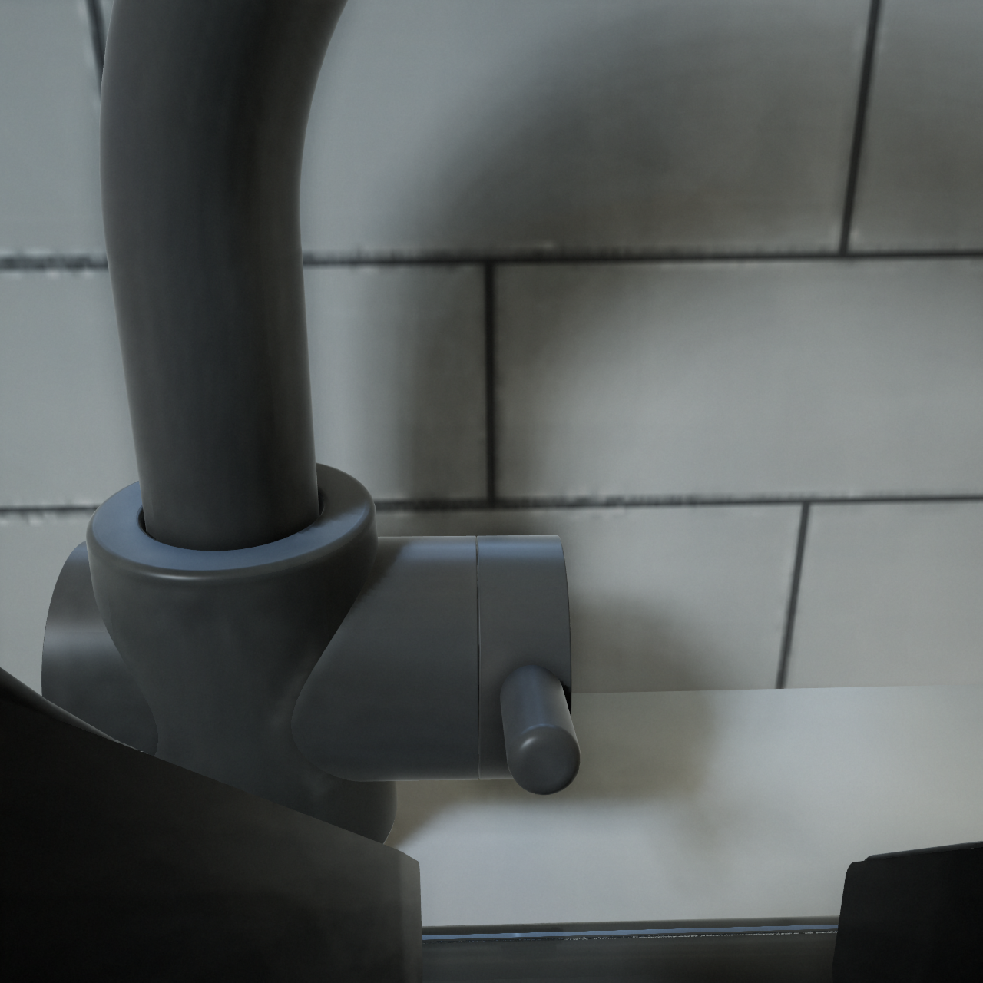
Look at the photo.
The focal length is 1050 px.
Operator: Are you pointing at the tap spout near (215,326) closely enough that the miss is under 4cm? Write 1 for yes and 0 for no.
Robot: 0
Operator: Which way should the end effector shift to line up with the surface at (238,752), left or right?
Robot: Left
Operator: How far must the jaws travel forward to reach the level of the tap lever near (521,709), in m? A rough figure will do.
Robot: Approximately 0.03m
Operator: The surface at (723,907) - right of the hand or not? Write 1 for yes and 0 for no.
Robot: 1
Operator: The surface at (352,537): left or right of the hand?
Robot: Left
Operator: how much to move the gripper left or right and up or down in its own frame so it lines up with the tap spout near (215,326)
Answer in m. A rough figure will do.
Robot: Left: 0.04m / up: 0.04m
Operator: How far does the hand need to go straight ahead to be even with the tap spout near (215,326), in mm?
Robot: Approximately 42mm
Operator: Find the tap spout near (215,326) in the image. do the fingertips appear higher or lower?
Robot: Lower
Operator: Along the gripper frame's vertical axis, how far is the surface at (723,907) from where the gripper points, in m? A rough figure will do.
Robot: Down: 0.04m
